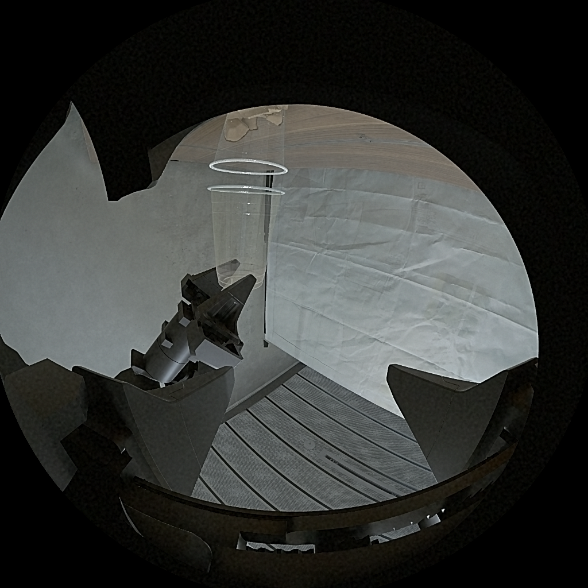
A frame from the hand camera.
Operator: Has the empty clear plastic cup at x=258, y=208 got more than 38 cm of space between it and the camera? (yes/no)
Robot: no
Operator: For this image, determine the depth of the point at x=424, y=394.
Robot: 7.0 cm
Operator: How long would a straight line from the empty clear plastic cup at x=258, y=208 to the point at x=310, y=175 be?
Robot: 64.0 cm
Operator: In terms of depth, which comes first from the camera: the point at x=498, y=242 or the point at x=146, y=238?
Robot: the point at x=498, y=242
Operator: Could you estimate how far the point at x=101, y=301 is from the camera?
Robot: 54.5 cm
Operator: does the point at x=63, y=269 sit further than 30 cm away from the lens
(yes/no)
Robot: yes
